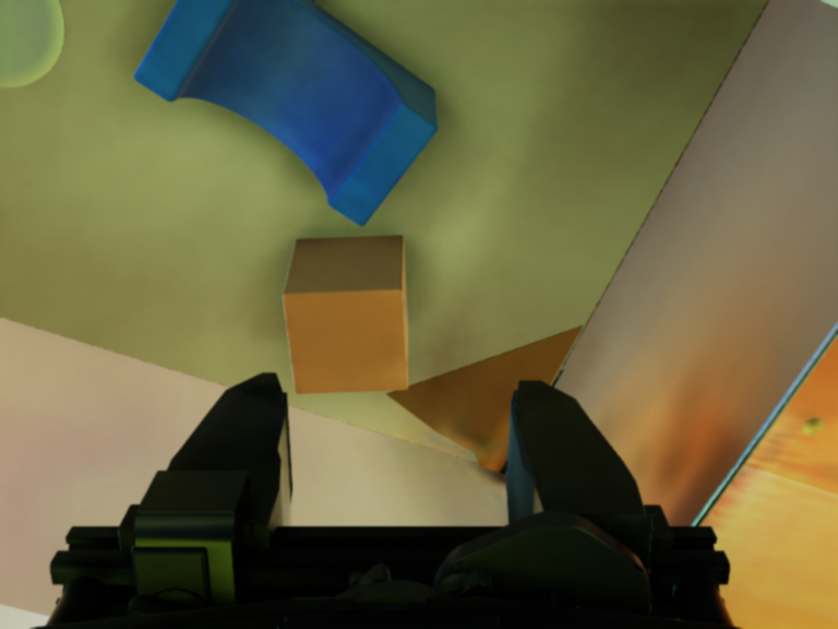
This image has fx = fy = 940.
* **the light brown block at (349,318) lateral offset relative to the gripper:** left 0.013 m
* **the light brown block at (349,318) offset above or below gripper aim (wrist camera):** up 0.006 m
* **forward distance from the gripper tips along the tool axis to the blue curved block at (385,118):** 0.045 m
* **the light brown block at (349,318) along-axis offset from the fingertips:** 0.048 m
* **gripper lateral delta to the blue curved block at (385,118):** left 0.004 m
* **Own-frame vertical end effector shift toward the blue curved block at (385,118):** up
* **point (536,309) forward offset from fingertips along the tool axis:** 0.082 m
* **side offset from the fingertips to point (545,331):** right 0.039 m
